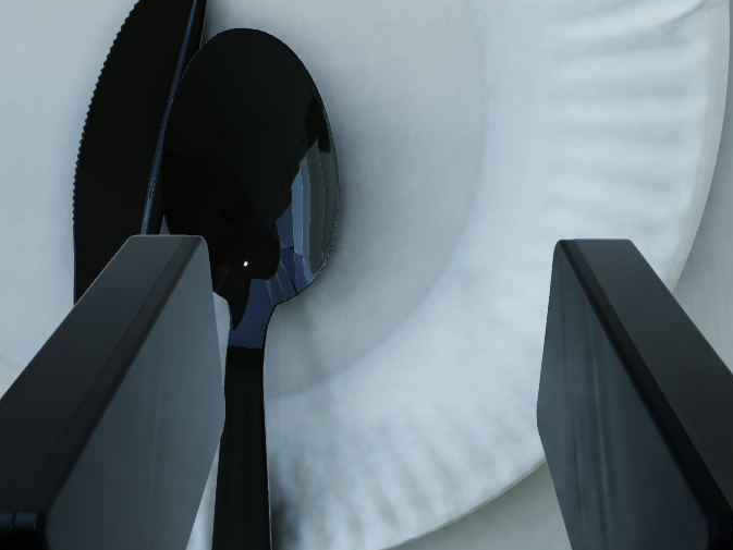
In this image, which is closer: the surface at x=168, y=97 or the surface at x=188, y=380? the surface at x=188, y=380
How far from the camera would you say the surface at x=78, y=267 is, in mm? 161 millimetres
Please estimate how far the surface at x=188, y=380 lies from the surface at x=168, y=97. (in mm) 99 millimetres
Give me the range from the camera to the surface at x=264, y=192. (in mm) 160 millimetres
